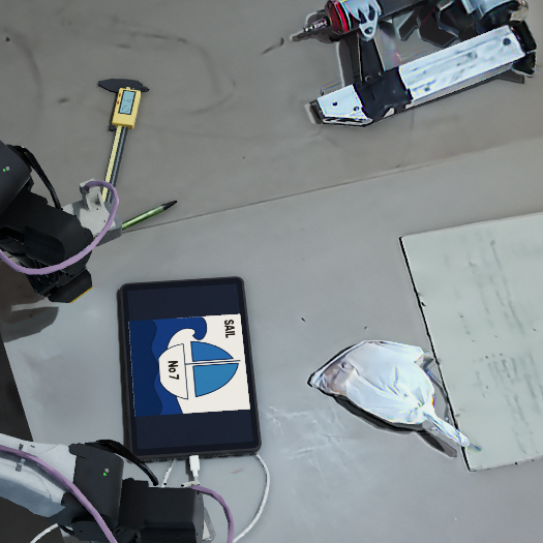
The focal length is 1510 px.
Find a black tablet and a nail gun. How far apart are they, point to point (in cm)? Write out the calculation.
Black tablet: pixel (168, 405), depth ~ 188.1 cm
Nail gun: pixel (448, 73), depth ~ 210.0 cm
Offset in the image plane ~ 59.2 cm
Depth offset = 210.0 - 188.1 = 21.9 cm
Straight-line distance = sqrt(offset in the image plane**2 + depth offset**2) = sqrt(59.2**2 + 21.9**2) = 63.1 cm
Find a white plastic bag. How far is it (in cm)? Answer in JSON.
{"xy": [364, 380], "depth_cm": 188.6}
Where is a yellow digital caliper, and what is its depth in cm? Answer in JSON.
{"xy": [128, 116], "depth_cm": 208.8}
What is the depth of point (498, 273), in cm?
198.9
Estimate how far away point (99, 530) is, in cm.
149.8
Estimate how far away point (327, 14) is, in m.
2.15
